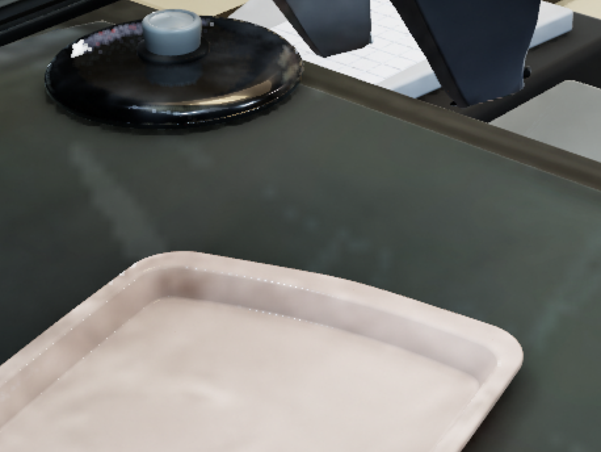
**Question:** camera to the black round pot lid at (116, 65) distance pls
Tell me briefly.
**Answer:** I'd say 807 millimeters.

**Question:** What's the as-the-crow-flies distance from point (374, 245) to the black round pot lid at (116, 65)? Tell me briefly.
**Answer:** Straight line: 179 millimeters.

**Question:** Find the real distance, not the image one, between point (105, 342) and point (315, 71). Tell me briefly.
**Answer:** The distance is about 243 millimeters.

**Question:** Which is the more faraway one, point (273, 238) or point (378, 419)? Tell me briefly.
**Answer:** My answer is point (273, 238).

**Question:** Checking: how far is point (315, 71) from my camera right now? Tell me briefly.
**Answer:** 831 millimeters.

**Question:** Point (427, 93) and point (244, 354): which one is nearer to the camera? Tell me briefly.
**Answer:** Point (244, 354).

